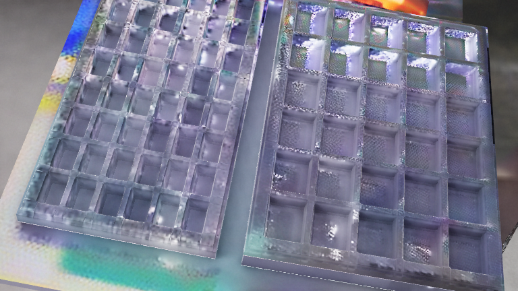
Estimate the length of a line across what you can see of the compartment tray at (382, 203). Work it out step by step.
True span ≈ 35.5 cm
Edges: (263, 124), (496, 161)
Span in pixels = √((496 - 263)² + (161 - 124)²) = 236 px
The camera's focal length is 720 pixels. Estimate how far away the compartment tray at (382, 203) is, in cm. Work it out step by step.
Depth = focal length · true span / span in pixels = 720 · 35.5 / 236 = 108.3 cm
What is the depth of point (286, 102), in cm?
113.7
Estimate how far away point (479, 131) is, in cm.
112.9
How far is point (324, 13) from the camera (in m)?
1.245
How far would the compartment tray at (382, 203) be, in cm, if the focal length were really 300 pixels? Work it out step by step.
Depth = focal length · true span / span in pixels = 300 · 35.5 / 236 = 45.1 cm
